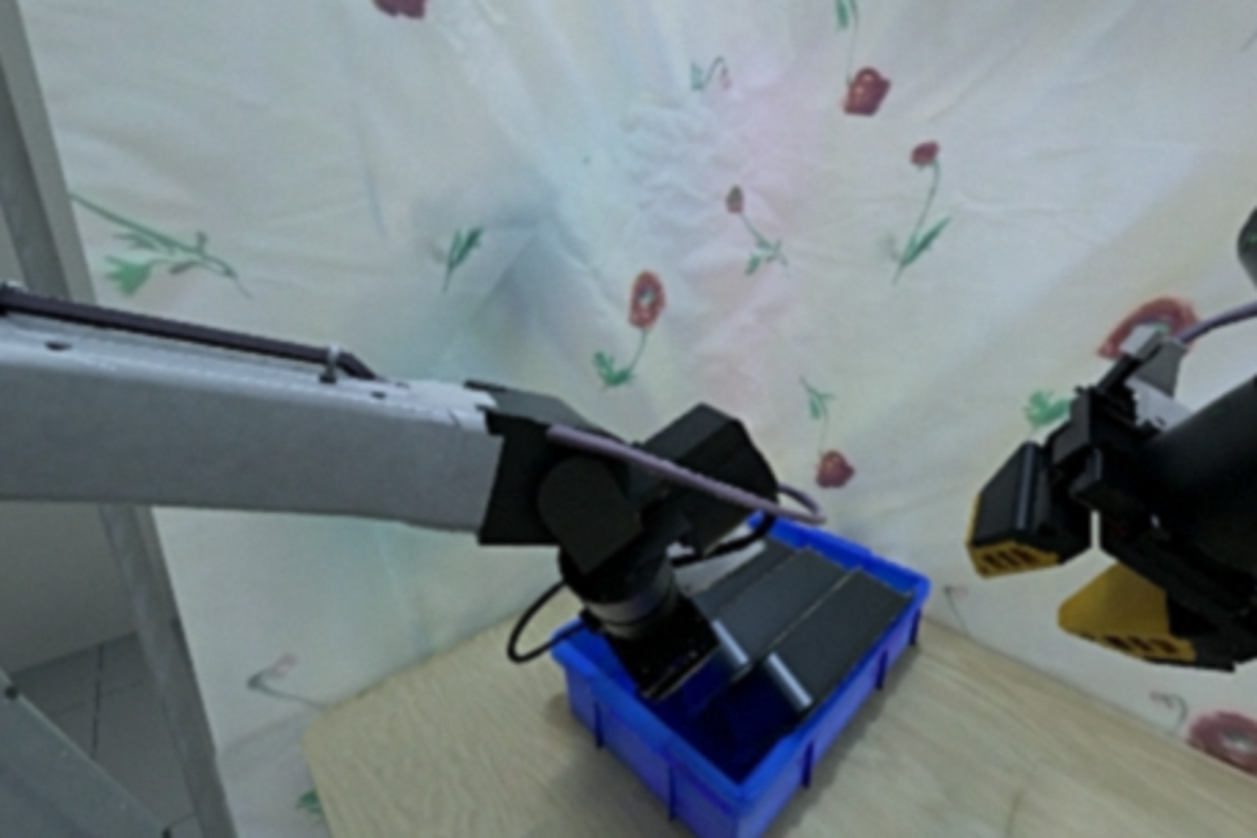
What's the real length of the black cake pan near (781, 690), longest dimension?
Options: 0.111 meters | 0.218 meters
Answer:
0.218 meters
